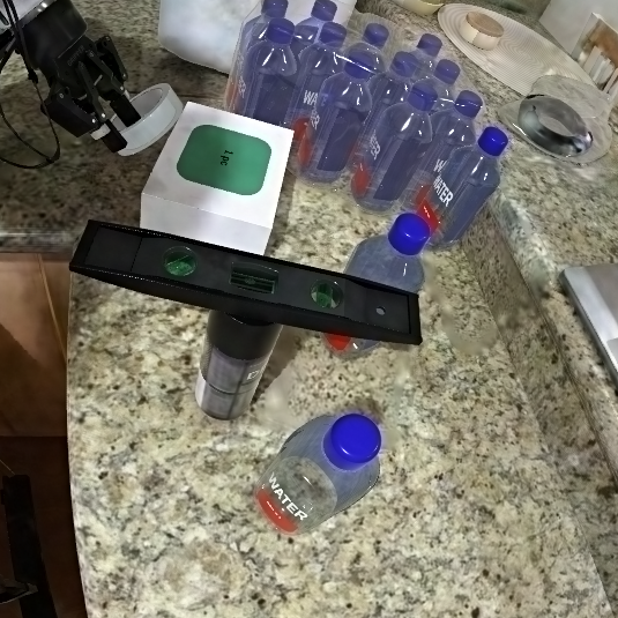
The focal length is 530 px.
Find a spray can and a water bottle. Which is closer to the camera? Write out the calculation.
Spray can: pixel (223, 389), depth ≈ 38.1 cm
Water bottle: pixel (455, 191), depth ≈ 59.1 cm
Depths: 38.1 < 59.1
Closer to the camera: spray can
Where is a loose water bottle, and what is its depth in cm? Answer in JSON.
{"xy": [307, 492], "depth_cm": 29.5}
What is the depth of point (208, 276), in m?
0.304
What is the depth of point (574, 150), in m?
0.703
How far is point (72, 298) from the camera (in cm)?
45.2
